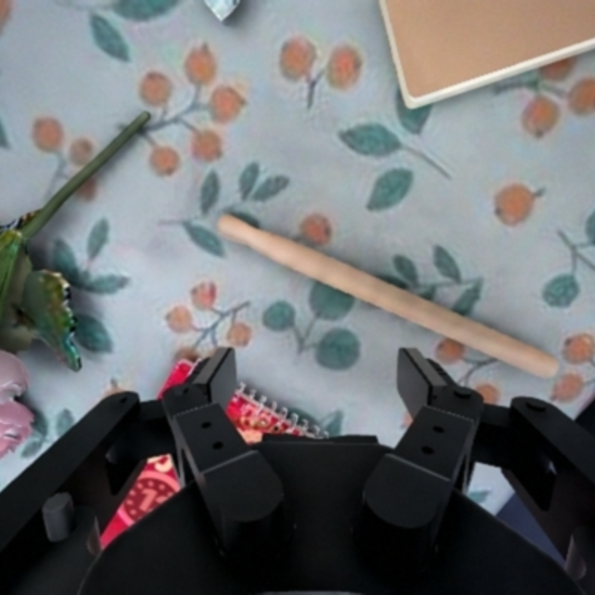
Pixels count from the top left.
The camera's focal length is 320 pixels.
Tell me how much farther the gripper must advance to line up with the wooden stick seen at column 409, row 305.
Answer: Roughly 55mm.
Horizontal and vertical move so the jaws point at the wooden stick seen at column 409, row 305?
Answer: 59mm to the right and 15mm up, roughly.
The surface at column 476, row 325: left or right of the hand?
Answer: From what I can see, right.
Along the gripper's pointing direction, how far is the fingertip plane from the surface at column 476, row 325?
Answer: 58mm from the fingertips.
